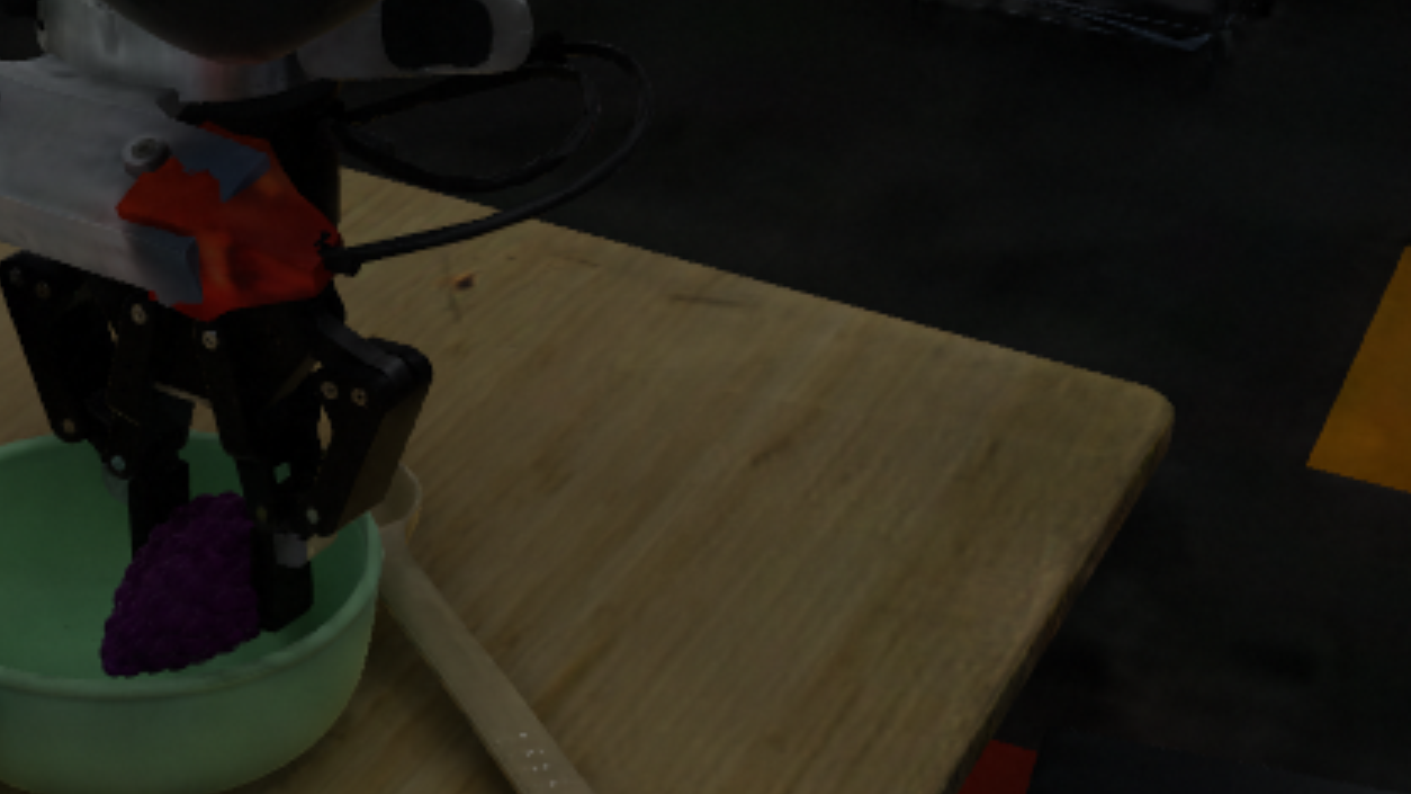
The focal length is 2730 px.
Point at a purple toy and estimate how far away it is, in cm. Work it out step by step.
Pixel: (197, 609)
Edge pixels: (170, 514), (181, 668)
Span in the image = √((181 − 170)² + (668 − 514)²) = 154 px
True span ≈ 5.0 cm
Distance = focal length × true span / span in the image = 2730 × 5.0 / 154 = 88.6 cm
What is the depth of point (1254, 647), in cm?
253.8
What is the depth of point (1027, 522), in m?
1.05
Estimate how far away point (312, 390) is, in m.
0.82
